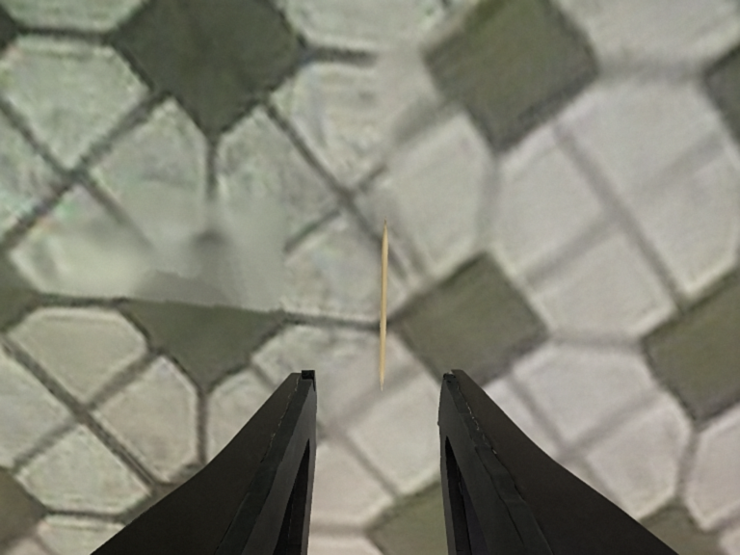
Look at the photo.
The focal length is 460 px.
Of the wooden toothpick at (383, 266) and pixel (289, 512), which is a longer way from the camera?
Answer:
The wooden toothpick at (383, 266)
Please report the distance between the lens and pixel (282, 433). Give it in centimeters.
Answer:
7cm
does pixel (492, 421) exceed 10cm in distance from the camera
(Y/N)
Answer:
N
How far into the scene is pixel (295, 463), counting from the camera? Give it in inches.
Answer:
3in
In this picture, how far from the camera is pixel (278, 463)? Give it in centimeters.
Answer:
6cm
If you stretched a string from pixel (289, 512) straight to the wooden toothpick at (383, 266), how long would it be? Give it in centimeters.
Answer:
8cm
